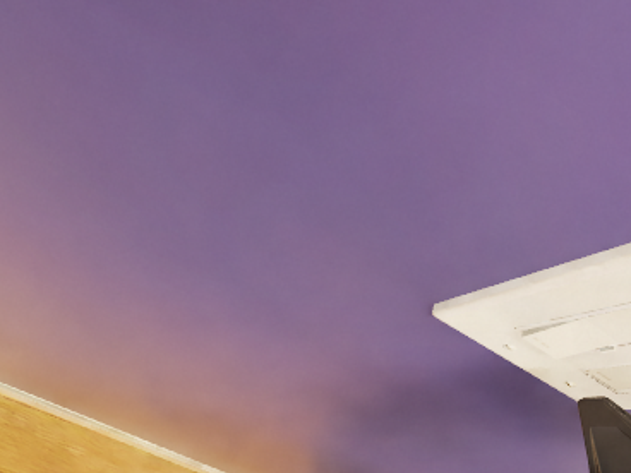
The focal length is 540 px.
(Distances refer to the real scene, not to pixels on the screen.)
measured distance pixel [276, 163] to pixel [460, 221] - 7 cm
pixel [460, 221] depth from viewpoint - 20 cm
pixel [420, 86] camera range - 16 cm
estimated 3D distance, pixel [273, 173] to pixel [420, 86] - 8 cm
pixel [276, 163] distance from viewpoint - 21 cm
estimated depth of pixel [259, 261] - 28 cm
